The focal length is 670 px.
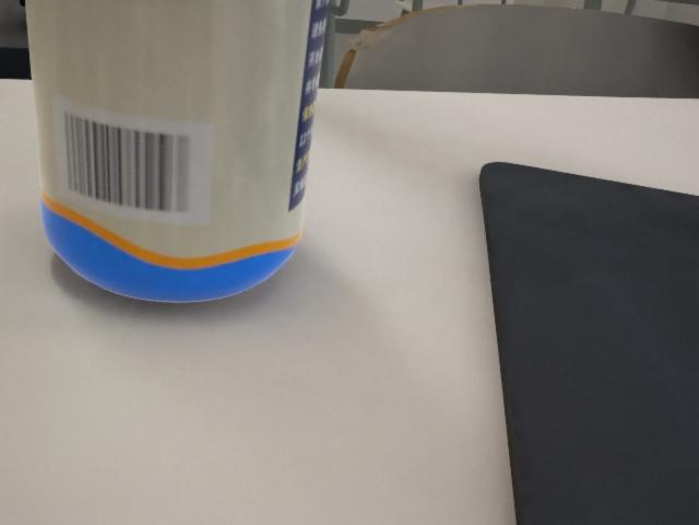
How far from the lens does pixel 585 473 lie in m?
0.13

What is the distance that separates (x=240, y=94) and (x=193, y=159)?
0.68 inches

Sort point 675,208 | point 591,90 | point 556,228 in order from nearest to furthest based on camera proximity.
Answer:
point 556,228
point 675,208
point 591,90

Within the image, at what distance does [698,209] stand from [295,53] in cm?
20.2

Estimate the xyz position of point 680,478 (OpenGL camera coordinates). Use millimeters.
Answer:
(66, -43, -133)

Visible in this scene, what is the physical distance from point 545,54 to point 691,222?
269mm

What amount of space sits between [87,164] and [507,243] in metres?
0.13

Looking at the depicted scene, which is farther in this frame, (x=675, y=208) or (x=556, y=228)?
(x=675, y=208)

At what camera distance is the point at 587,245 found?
22.5 cm

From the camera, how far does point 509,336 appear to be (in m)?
0.17

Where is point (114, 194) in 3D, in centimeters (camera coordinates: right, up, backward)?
(-5.2, 1.5, -14.8)

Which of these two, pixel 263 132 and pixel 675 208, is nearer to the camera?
pixel 263 132

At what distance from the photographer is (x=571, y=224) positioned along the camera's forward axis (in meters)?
0.24

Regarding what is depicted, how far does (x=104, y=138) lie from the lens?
142 millimetres

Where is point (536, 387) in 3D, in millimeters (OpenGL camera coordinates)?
(43, -28, -153)

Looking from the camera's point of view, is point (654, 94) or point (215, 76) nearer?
point (215, 76)

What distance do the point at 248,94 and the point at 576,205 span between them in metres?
0.16

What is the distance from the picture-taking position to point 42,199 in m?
0.17

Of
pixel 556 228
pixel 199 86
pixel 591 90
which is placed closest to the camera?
pixel 199 86

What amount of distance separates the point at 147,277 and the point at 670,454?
0.12 metres

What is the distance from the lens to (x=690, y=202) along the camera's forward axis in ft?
0.92

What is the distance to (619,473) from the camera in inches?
5.18

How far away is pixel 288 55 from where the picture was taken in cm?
14.6
